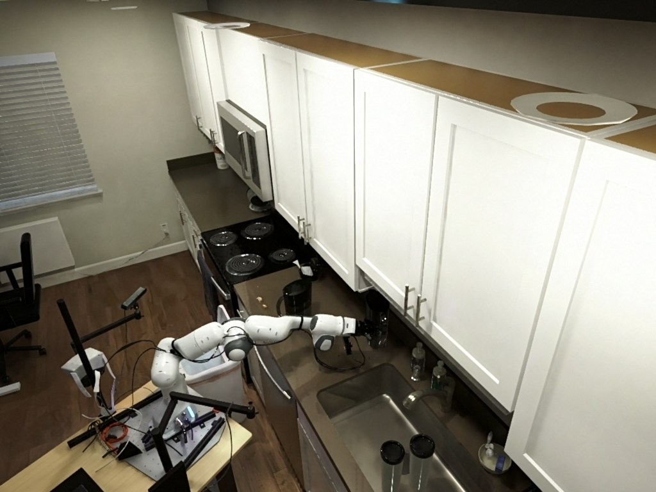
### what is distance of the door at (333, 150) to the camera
Roughly 1.8 m.

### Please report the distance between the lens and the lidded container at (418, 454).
The camera is 1.8 m from the lidded container at (418, 454).

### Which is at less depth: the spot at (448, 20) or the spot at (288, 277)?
The spot at (448, 20) sits closer.

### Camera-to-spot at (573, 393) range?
Approximately 1.0 m.

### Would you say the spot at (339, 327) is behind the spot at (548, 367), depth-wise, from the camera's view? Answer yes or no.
Yes

